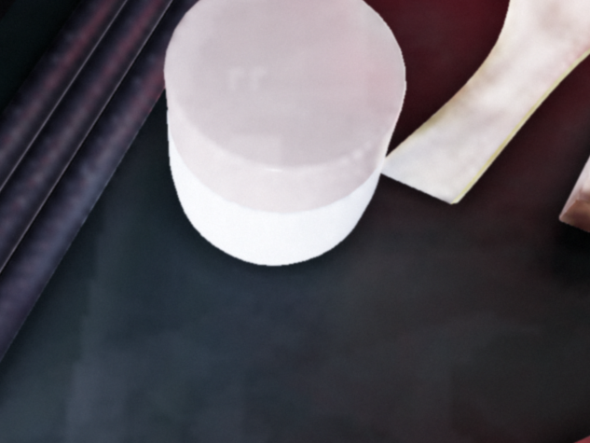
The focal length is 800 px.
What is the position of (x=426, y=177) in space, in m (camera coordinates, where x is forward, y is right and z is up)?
(0.164, 0.027, 0.009)

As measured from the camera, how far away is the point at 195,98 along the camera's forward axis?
0.407 feet

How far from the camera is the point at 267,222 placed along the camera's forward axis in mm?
136

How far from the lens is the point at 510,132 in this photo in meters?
0.165

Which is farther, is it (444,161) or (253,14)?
(444,161)

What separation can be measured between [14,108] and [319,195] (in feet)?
0.240

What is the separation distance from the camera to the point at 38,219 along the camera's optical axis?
6.10 inches

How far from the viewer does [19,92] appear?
0.546ft

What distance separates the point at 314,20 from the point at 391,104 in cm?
2.0

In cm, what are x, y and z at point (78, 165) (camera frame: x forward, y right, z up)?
(16.0, -4.3, 1.1)

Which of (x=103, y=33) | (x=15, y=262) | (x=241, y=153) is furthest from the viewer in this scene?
(x=103, y=33)

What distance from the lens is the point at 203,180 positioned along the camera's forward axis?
0.132m

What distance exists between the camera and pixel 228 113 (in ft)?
0.405

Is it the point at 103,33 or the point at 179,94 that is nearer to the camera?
the point at 179,94

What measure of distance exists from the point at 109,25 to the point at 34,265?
0.202 feet

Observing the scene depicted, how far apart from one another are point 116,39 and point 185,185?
5.0 centimetres

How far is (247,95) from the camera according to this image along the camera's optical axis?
125 mm
